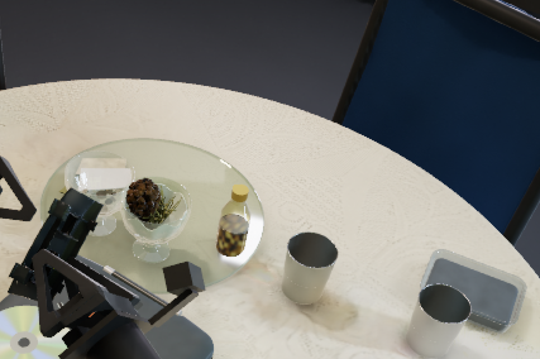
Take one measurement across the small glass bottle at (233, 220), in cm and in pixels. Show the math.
Real size ≈ 4.2 cm
Opposite edges: (220, 218), (250, 223)
Size in pixels = √((250 - 220)² + (223 - 218)²) = 30 px
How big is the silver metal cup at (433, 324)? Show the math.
Real size ≈ 10.1 cm
Opposite edges: (419, 354), (453, 287)
Size in pixels = √((453 - 419)² + (354 - 287)²) = 75 px
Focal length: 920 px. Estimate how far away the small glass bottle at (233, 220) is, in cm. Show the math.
Distance from the camera = focal length · real size / size in pixels = 920 · 4.2 / 30 = 128.8 cm
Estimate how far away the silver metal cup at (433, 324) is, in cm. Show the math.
Distance from the camera = focal length · real size / size in pixels = 920 · 10.1 / 75 = 123.9 cm
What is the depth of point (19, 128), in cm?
149.9
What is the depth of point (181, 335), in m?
1.181
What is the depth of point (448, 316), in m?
1.246
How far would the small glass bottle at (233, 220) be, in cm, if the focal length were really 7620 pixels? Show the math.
Distance from the camera = focal length · real size / size in pixels = 7620 · 4.2 / 30 = 1066.8 cm
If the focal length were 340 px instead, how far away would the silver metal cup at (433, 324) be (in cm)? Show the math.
Distance from the camera = focal length · real size / size in pixels = 340 · 10.1 / 75 = 45.8 cm
